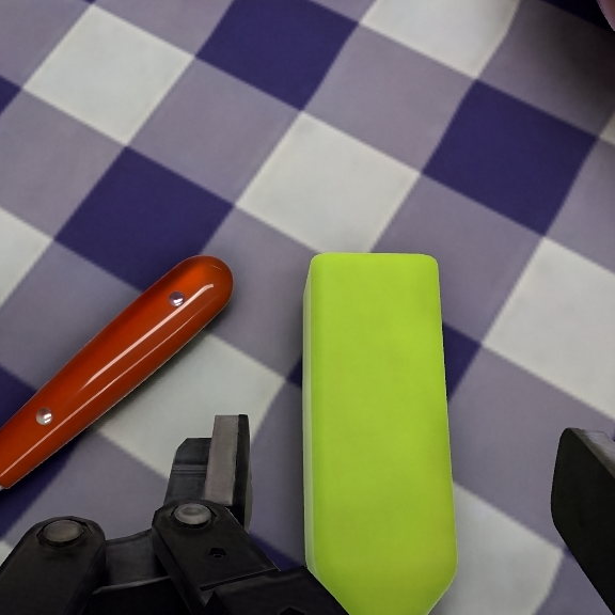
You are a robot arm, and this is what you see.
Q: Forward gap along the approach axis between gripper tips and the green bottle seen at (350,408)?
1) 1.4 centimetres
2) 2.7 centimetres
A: 2) 2.7 centimetres
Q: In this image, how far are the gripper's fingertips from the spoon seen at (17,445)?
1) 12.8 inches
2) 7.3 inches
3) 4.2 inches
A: 3) 4.2 inches
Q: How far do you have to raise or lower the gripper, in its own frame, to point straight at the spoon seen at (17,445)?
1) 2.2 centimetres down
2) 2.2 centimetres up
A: 1) 2.2 centimetres down
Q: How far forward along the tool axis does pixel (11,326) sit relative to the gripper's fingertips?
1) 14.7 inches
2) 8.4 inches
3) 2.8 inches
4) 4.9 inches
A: 3) 2.8 inches
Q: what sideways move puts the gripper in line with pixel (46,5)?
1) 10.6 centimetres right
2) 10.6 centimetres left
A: 2) 10.6 centimetres left
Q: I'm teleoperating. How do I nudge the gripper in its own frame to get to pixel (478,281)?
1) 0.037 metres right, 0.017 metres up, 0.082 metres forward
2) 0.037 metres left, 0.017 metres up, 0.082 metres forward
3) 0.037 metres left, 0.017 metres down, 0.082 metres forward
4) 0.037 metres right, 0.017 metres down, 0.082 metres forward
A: 1) 0.037 metres right, 0.017 metres up, 0.082 metres forward
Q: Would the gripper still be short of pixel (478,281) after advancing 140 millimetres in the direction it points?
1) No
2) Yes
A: 1) No
